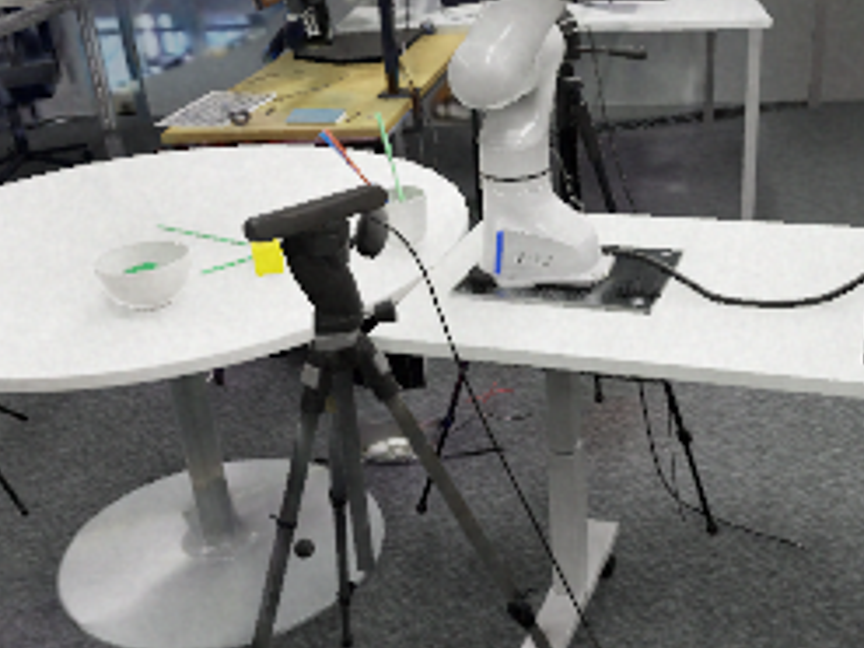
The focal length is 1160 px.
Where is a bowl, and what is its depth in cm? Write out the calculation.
Position in the image: (166, 288)
Edges: (98, 276), (188, 276)
Span in the image = 188 - 98 = 90 px
True span ~ 13.8 cm
Distance from the camera = focal length * true span / span in the image = 1160 * 13.8 / 90 = 177.9 cm
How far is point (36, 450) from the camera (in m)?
3.026
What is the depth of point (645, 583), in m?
2.366
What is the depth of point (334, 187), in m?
2.417
